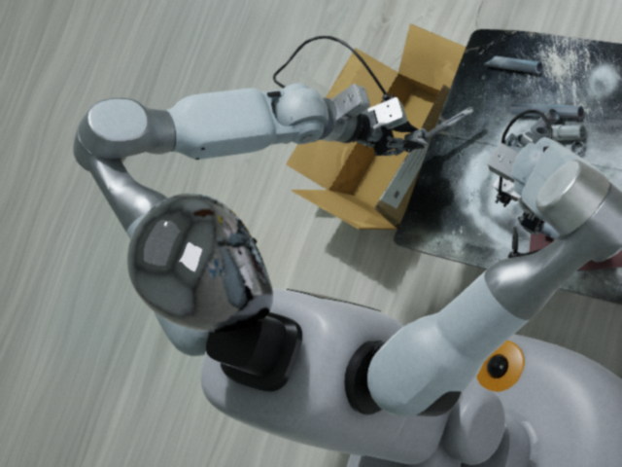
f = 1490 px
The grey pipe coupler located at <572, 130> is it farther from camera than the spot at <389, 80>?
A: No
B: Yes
A
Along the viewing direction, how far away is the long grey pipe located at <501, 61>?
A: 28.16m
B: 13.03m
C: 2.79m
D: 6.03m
C
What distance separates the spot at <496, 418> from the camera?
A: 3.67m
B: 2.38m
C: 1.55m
B
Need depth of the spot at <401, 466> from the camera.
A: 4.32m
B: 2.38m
B
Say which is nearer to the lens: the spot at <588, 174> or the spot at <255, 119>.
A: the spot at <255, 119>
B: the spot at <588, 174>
B
